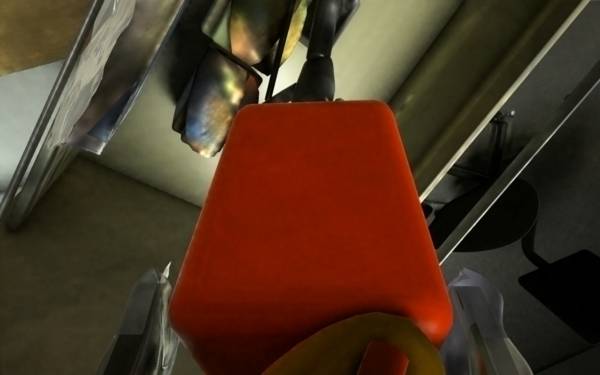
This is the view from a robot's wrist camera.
Compared with the jaws, the clear bag at pixel (x=132, y=50) is off to the left.
Along where the gripper points, the separation between its tips and the clear bag at pixel (x=132, y=50) is 182 millimeters.
